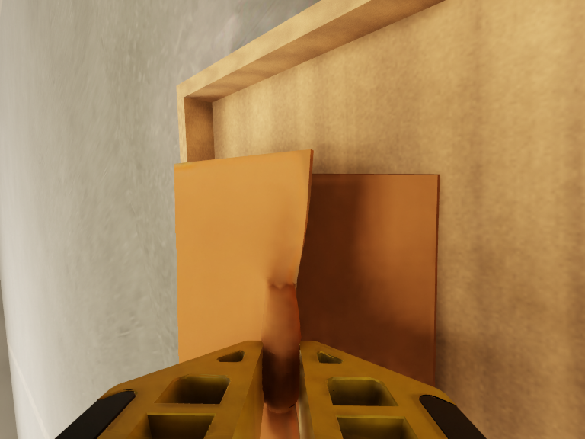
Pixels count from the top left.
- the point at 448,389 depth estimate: 0.108 m
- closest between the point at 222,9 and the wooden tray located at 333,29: The wooden tray located at 333,29
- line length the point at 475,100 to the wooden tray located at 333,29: 0.052 m
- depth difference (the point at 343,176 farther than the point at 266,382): 0.046 m
